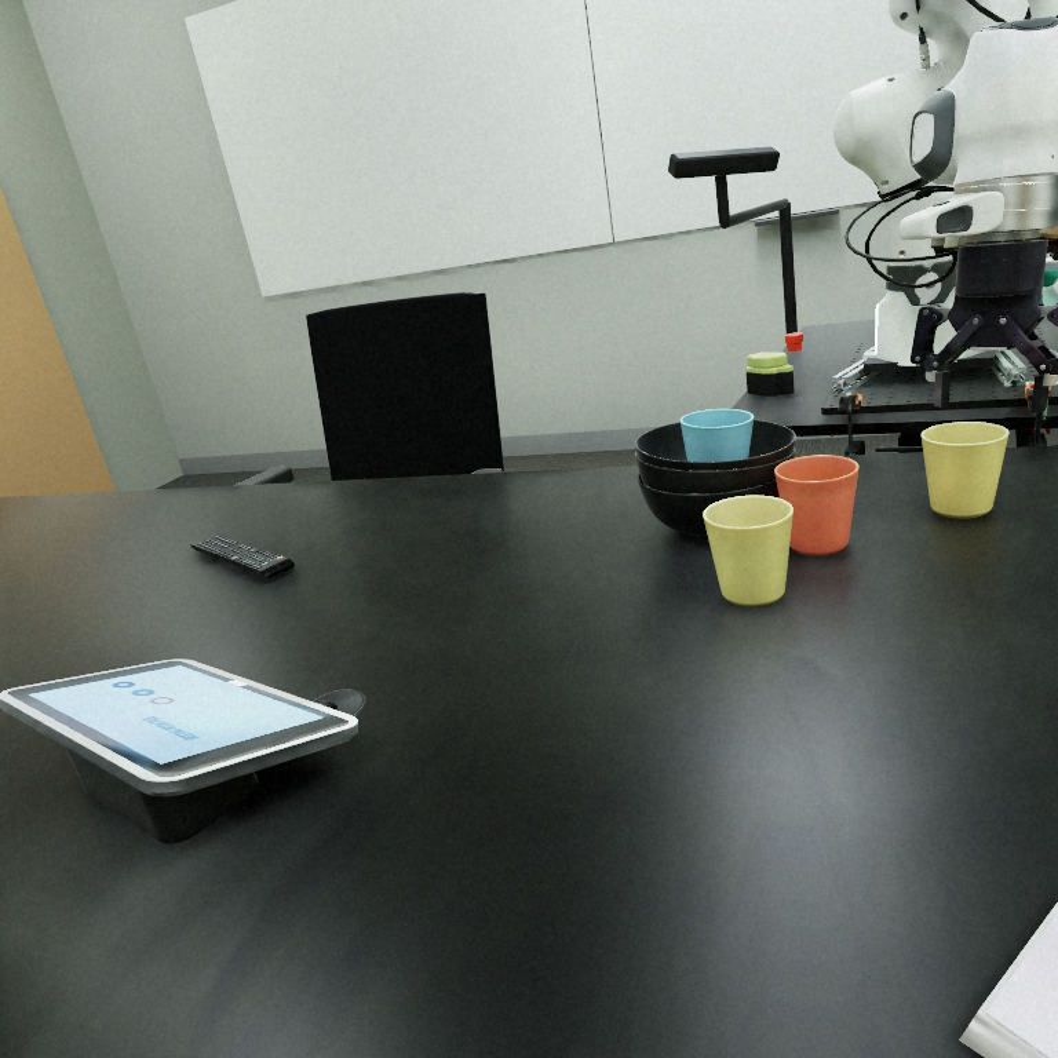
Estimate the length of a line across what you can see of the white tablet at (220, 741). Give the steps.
Actual span: about 21.5 cm
Opposite edges: (76, 768), (355, 717)
Apparent span = sqrt((355 - 76)^2 + (768 - 717)^2) = 284 px
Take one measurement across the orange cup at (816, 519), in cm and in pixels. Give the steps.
Actual span: about 10.5 cm
Opposite edges: (816, 454), (816, 555)
Apparent span = 555 - 454 = 101 px
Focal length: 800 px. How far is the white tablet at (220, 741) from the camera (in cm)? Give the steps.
Distance = focal length * actual span / apparent span = 800 * 21.5 / 284 = 60.6 cm
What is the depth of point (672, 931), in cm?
42.0
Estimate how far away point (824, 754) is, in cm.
52.6
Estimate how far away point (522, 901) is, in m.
0.455
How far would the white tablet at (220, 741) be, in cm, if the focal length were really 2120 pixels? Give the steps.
Distance = focal length * actual span / apparent span = 2120 * 21.5 / 284 = 160.5 cm
